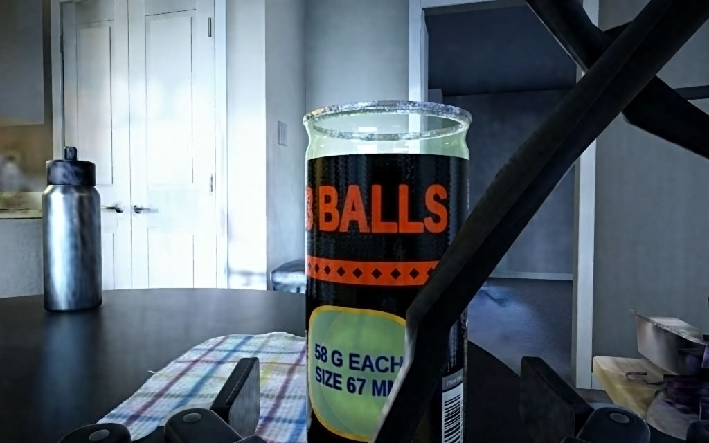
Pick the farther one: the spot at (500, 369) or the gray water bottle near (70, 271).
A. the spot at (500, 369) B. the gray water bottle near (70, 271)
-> B
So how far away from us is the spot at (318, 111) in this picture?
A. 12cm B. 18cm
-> B
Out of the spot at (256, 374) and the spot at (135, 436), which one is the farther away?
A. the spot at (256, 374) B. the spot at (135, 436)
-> B
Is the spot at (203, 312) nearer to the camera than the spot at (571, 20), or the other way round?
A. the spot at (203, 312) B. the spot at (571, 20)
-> B
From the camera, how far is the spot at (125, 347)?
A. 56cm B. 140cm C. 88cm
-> A
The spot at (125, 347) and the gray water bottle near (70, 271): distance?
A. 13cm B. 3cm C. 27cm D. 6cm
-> C
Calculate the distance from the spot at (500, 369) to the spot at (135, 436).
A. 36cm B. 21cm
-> A
